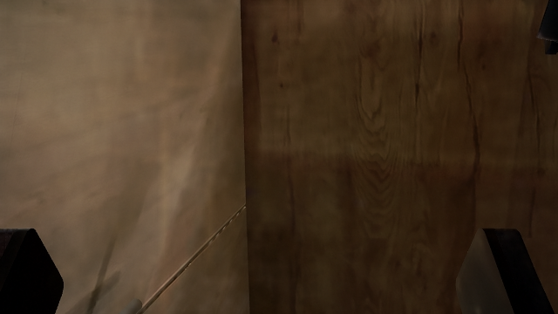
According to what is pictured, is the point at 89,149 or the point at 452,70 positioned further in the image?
the point at 452,70

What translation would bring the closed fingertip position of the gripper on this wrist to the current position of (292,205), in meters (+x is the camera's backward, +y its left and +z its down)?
(-0.824, -0.030, 0.082)

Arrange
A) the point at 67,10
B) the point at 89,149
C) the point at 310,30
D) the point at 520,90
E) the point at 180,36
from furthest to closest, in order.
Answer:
the point at 310,30
the point at 520,90
the point at 180,36
the point at 89,149
the point at 67,10

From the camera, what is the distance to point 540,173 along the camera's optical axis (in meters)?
0.79

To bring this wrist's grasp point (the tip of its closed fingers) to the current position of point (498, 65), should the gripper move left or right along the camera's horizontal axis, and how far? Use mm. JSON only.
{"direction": "right", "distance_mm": 352}

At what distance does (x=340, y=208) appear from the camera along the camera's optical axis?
90.8cm

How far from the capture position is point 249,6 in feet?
2.81

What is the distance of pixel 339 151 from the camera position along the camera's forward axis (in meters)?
0.88

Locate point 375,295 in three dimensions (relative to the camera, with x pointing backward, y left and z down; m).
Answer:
(-0.935, -0.186, 0.267)

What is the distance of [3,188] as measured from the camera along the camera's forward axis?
13.64 inches

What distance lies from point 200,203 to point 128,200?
175 mm

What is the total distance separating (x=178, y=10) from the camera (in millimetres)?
572

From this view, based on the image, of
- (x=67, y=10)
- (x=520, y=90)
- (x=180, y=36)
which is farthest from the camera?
(x=520, y=90)

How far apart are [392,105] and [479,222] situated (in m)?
0.25

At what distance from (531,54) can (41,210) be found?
0.71 metres

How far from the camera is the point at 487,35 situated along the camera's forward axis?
0.76m

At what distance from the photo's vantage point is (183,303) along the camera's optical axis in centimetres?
63.4

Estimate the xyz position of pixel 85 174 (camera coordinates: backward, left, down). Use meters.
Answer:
(-0.431, 0.172, 0.016)

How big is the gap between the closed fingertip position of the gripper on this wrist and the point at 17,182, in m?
0.31

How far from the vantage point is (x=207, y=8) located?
64.6cm

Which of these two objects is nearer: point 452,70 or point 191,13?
point 191,13

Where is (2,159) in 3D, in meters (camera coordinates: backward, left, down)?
(-0.343, 0.196, 0.002)

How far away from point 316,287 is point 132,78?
2.051 ft

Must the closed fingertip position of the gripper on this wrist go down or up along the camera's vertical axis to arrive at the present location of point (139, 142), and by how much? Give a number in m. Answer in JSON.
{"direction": "up", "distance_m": 0.026}

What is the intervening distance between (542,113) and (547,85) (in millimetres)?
44

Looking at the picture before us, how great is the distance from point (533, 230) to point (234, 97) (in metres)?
0.55
